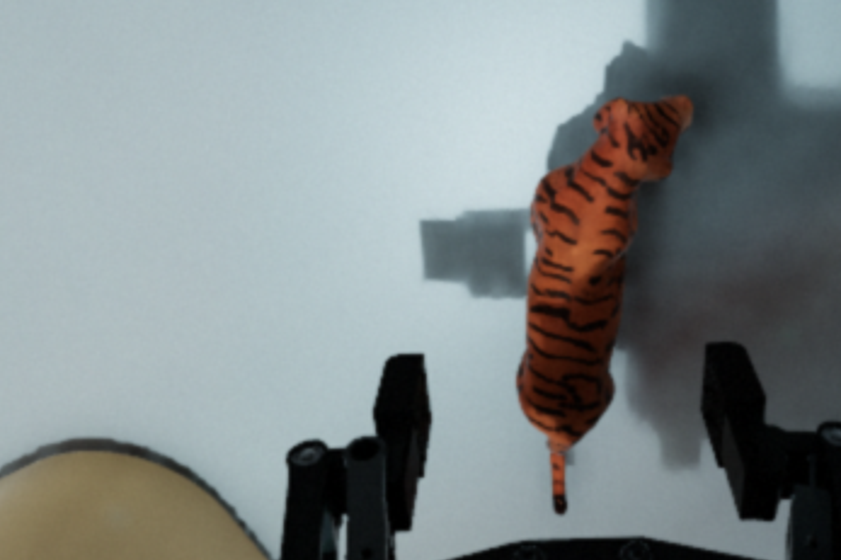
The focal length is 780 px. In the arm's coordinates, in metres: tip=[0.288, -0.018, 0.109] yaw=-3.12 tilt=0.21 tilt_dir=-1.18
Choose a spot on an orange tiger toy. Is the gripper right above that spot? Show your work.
Orange tiger toy: pixel (590, 299)
Spot straight below the gripper: (568, 361)
Error right in the image ≈ 0.005 m
Error up in the image ≈ 0.014 m
Image right, in the arm's axes = (cos(yaw), sin(yaw)) = (cos(-3.12), sin(-3.12)) = (-1.000, -0.022)
Image up, in the arm's axes = (-sin(yaw), cos(yaw)) = (0.022, -1.000)
Move = error right × image right + error up × image up = 0.005 × (-1.000, -0.022) + 0.014 × (0.022, -1.000) = (-0.005, -0.014) m
Target = tip + move = (0.288, -0.018) + (-0.005, -0.014) = (0.283, -0.032) m
Distance to move = √((-0.005)² + (-0.014)²) = 0.015 m
Lined up (within 0.02 m)? 0.015 < 0.02, so yes
